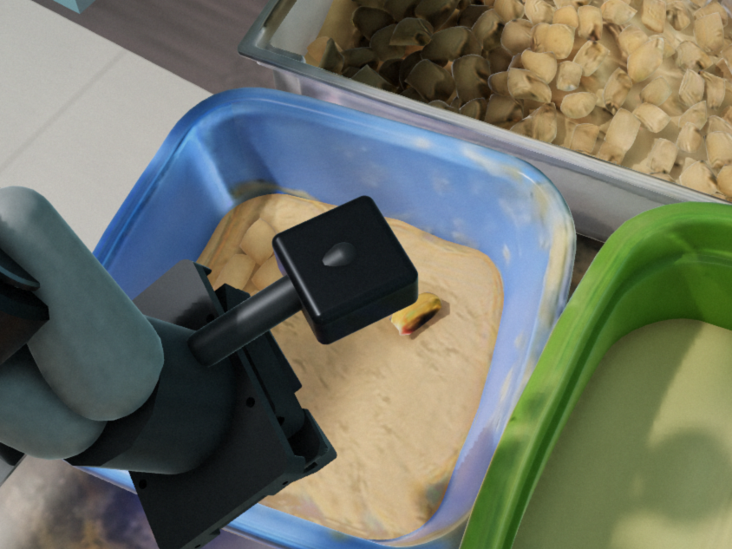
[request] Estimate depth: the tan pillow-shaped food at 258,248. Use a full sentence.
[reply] Along the camera's viewing axis, the tan pillow-shaped food at 258,248 is 639 mm out.
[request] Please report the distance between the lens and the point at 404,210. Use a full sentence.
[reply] The distance between the lens and the point at 404,210 is 643 mm.
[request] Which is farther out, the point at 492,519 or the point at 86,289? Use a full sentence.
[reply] In terms of distance to the camera, between the point at 492,519 and the point at 86,289 the larger belongs to the point at 492,519.
